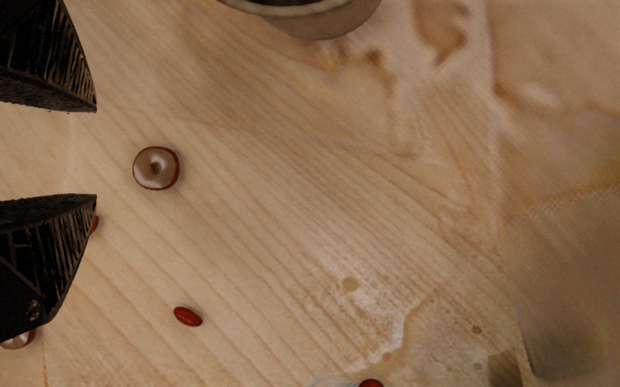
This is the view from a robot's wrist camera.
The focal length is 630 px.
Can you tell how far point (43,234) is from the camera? approx. 5.9 inches
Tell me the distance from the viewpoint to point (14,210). approx. 6.0 inches
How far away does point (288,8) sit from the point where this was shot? approx. 6.0 inches
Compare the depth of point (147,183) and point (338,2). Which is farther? point (147,183)
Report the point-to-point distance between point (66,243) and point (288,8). approx. 3.2 inches
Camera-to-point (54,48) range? approx. 6.0 inches
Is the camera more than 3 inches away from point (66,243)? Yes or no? yes
